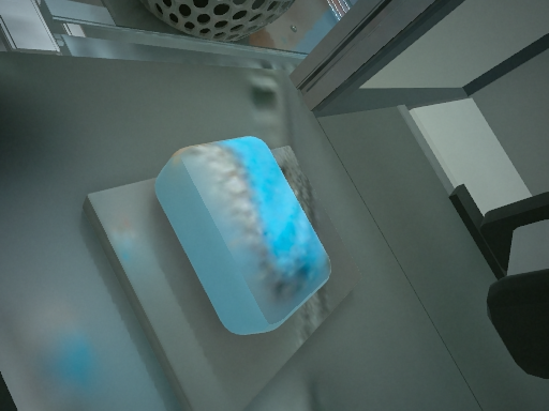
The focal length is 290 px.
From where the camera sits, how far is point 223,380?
132 millimetres

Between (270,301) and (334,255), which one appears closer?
(270,301)

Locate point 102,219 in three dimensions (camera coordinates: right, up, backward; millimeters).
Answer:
(-75, -6, -127)

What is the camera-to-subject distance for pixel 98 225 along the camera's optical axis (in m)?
0.13

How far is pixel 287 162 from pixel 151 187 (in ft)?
0.35

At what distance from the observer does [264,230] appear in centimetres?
12.8

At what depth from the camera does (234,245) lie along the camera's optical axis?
0.12 meters

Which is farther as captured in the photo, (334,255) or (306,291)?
(334,255)

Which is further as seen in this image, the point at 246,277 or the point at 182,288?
the point at 182,288

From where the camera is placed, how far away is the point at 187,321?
0.434 ft

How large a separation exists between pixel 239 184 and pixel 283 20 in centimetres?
30.8

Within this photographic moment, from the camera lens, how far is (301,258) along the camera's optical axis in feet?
0.45

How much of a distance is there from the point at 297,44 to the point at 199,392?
0.36 meters

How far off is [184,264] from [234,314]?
0.04 meters

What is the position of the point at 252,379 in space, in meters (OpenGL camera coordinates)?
(-0.011, -0.084, -0.140)

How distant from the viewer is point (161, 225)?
142 millimetres

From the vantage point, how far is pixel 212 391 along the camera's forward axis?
5.02 inches
